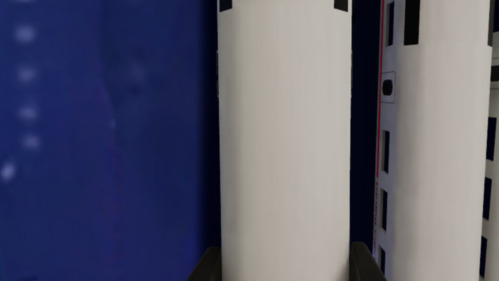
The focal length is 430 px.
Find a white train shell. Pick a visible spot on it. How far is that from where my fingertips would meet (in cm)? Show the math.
Where the fingertips would meet: pixel (285, 259), depth ≈ 11.5 cm
White train shell: pixel (428, 96), depth ≈ 13.5 cm
Ahead = object depth - fingertip depth = 13.5 - 11.5 = 2.0 cm
Right of the fingertips ≈ 4.4 cm
Down from the fingertips ≈ -4.5 cm
Straight-line distance = √(ahead² + right² + down²) = √(2.0² + 4.4² + (-4.5)²) = 6.6 cm
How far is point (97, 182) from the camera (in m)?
0.176
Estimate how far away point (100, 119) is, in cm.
17.3
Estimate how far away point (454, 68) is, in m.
0.133
